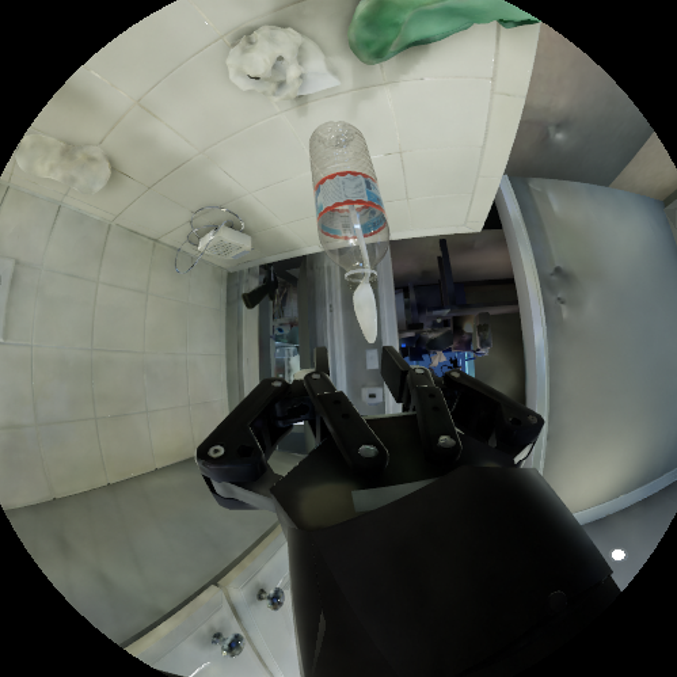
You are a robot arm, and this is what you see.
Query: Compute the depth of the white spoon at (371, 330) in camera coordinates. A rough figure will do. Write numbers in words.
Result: Eight inches.
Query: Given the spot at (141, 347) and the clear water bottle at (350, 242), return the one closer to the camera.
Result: The clear water bottle at (350, 242).
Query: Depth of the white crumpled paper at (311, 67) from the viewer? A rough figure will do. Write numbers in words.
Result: Five inches.
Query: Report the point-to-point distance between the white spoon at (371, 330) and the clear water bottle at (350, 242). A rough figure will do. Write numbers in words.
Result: Three inches.
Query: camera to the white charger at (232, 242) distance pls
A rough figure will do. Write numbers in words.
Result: Sixteen inches.
